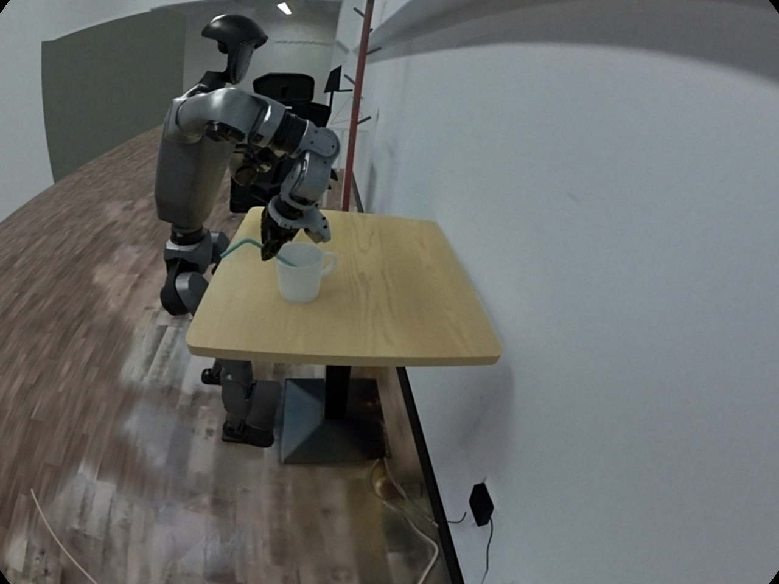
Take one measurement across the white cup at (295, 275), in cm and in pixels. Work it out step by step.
Real size ~ 12.4 cm
Edges: (282, 296), (316, 245)
Size in the image = sqrt((316 - 282)**2 + (296 - 245)**2) = 61 px
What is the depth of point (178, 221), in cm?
63.2
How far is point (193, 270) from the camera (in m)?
0.73
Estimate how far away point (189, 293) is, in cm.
66.0
